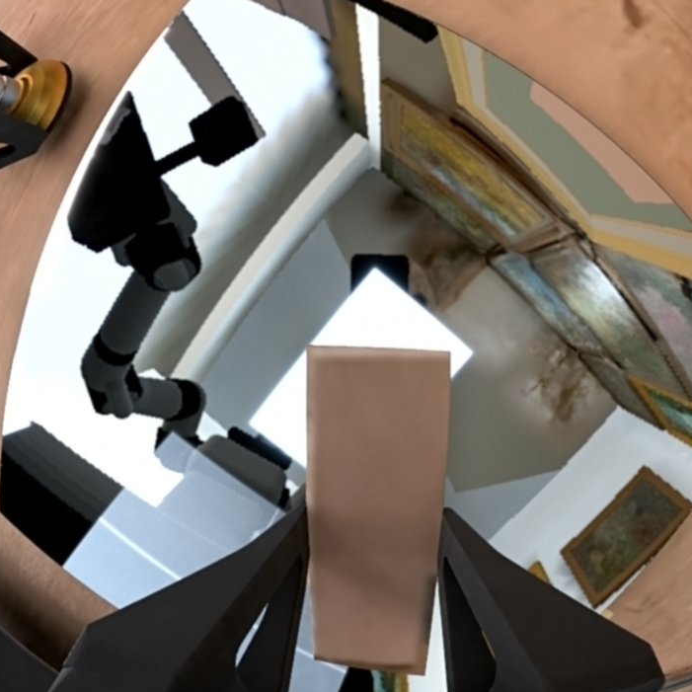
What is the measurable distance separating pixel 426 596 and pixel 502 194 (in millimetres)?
141

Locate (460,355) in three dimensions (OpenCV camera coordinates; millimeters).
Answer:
(42, 3, 142)

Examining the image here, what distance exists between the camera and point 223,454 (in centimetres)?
15.6

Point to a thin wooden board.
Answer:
(367, 621)

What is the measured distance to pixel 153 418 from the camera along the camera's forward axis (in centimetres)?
15.7

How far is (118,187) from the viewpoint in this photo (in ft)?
0.473

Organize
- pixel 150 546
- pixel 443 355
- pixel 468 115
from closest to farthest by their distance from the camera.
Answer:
pixel 443 355
pixel 468 115
pixel 150 546

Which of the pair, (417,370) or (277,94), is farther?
(277,94)

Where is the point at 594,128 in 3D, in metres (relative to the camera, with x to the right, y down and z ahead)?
(0.097, -0.092, 0.124)

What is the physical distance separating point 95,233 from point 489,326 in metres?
0.167

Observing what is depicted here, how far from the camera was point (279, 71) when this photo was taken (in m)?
0.133

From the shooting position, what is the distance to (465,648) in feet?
0.242

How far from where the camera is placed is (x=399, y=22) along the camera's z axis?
12.5cm

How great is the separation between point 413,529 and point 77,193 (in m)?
0.192

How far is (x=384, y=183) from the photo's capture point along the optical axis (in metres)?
0.136

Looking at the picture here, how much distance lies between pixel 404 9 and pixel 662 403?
200 mm

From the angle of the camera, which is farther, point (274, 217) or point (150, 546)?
point (150, 546)

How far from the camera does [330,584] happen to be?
108 millimetres
